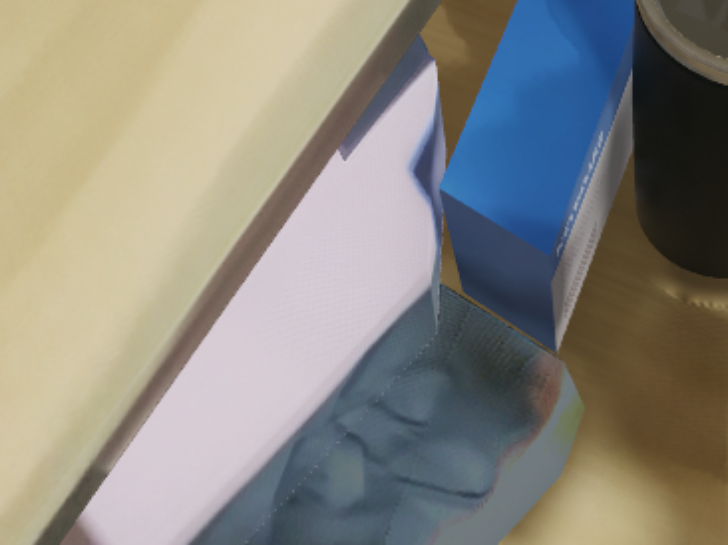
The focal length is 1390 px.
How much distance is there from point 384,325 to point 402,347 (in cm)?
2.3

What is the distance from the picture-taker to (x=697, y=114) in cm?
46.5

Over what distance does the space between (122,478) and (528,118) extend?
0.194 metres

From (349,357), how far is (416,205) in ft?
0.210

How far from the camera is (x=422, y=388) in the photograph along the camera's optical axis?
544mm

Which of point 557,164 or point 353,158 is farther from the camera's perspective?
point 353,158

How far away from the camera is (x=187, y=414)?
1.628ft

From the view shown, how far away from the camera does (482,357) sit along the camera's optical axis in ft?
1.793

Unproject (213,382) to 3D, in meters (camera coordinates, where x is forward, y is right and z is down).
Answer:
(0.501, -0.053, 0.039)

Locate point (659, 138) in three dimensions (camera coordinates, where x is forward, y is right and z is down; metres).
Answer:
(0.500, 0.108, -0.049)

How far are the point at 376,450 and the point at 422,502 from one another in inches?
1.08

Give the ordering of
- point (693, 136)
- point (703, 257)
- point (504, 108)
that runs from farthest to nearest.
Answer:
point (703, 257) > point (504, 108) > point (693, 136)

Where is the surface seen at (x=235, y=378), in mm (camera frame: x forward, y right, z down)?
(502, -46, 38)

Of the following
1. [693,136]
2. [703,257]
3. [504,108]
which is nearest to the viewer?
[693,136]

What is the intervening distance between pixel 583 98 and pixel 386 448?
0.502 ft

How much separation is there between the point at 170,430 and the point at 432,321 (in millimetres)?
114

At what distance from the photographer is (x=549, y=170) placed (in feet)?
1.639

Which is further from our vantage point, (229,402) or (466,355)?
(466,355)

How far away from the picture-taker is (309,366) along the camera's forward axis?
1.654 ft

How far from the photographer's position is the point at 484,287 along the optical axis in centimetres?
56.9

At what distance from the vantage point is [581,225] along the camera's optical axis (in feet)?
1.758

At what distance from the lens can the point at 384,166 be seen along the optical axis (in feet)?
1.747
